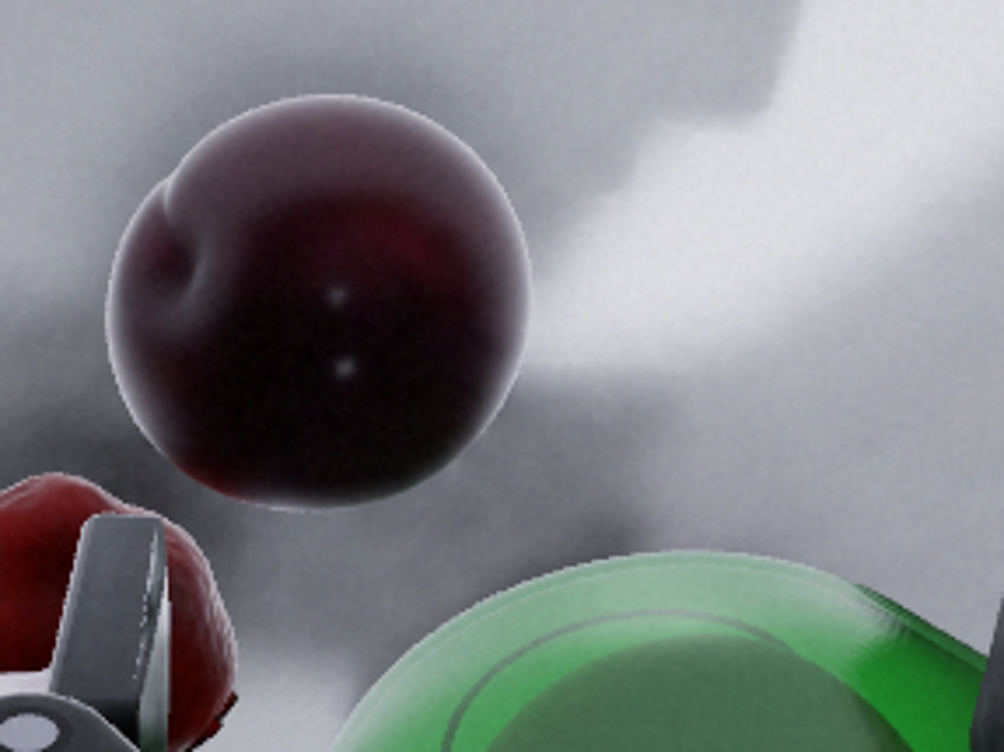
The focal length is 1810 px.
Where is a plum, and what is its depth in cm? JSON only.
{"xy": [397, 320], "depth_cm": 20.5}
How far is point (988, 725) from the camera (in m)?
0.166
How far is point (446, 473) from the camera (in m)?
0.278
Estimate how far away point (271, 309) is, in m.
0.205
